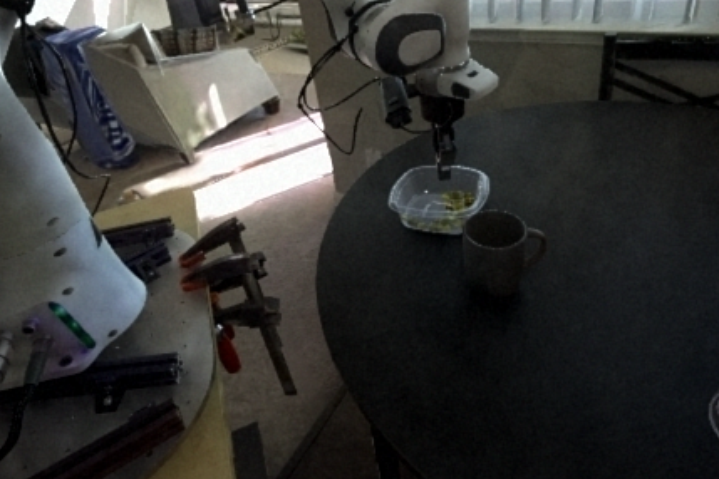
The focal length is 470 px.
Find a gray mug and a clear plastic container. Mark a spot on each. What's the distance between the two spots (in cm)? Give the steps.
Gray mug: pixel (483, 240), depth ≈ 72.2 cm
Clear plastic container: pixel (419, 198), depth ≈ 93.3 cm
Offset across the image ≈ 9.0 cm
Depth offset = 93.3 − 72.2 = 21.1 cm
Distance = √(offset across the image² + depth offset²) = √(9.0² + 21.1²) = 22.9 cm
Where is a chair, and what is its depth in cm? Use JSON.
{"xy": [657, 49], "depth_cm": 117.3}
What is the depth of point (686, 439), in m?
0.49
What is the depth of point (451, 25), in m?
0.67
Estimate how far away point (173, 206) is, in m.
0.86
